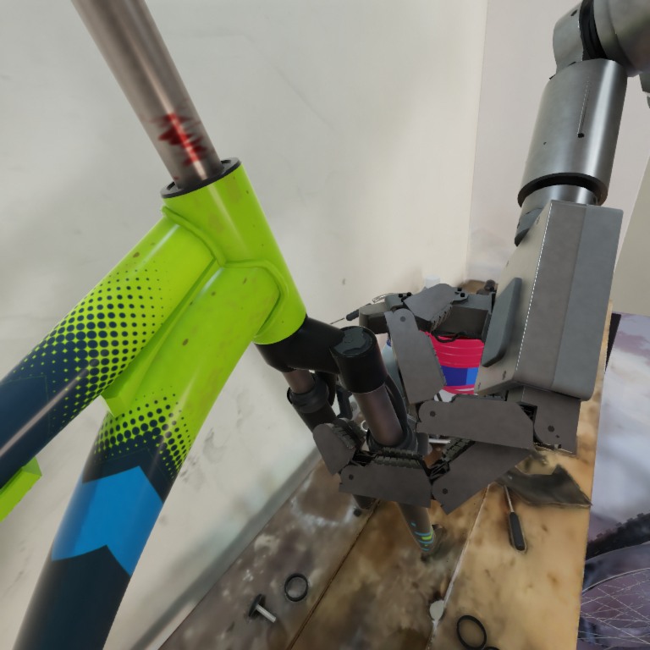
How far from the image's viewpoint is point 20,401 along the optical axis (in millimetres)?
154

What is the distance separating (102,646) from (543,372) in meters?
0.280

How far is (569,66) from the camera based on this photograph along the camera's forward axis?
235mm

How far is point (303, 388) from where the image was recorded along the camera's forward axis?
1.219 feet

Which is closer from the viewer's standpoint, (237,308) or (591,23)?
(237,308)

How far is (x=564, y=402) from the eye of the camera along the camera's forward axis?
0.165 m

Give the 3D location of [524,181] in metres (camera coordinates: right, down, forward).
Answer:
(0.134, -0.097, 0.234)

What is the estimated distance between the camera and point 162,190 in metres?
0.194

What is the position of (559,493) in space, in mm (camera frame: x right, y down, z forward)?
(388, 278, 574)

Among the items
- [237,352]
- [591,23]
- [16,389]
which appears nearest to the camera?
[16,389]

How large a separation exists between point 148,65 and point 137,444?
182mm

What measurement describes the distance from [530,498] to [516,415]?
0.522m

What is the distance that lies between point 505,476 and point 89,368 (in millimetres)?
645

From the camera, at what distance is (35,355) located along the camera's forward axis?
163 millimetres

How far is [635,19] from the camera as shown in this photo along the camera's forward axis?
209 mm

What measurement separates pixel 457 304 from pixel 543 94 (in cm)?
16.0

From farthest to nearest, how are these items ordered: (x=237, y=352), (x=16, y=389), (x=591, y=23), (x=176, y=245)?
(x=591, y=23), (x=237, y=352), (x=176, y=245), (x=16, y=389)

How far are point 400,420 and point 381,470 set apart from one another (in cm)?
12.8

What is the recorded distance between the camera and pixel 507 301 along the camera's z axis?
0.206 metres

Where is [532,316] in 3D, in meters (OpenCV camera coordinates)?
(0.102, -0.004, 0.171)

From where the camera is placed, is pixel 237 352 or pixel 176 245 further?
pixel 237 352

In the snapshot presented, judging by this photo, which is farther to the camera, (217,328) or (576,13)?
(576,13)

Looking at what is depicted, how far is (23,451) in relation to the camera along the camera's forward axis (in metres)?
0.157
